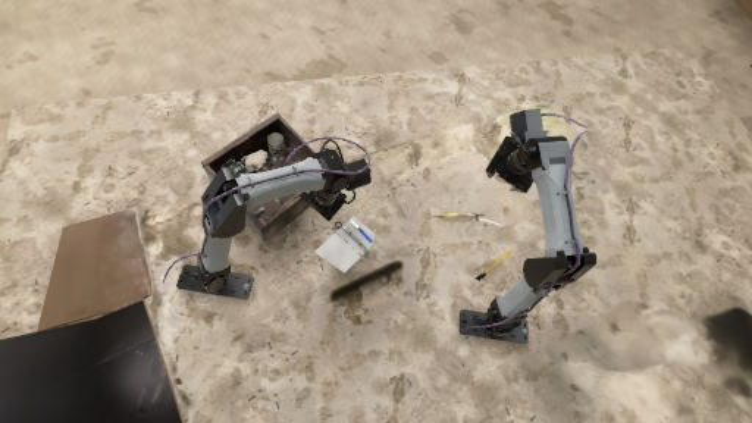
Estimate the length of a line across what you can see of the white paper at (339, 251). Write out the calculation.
Real size ≈ 10.8 cm
Edge pixels: (327, 239), (352, 264)
Size in the image = √((352 − 327)² + (264 − 239)²) = 35 px
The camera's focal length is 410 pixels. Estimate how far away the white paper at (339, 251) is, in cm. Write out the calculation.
Distance = focal length × real size / size in the image = 410 × 10.8 / 35 = 126.5 cm
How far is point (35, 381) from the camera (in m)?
1.005
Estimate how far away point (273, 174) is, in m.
0.847
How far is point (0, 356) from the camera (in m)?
1.020
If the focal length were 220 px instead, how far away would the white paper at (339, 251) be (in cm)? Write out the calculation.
Distance = focal length × real size / size in the image = 220 × 10.8 / 35 = 67.9 cm
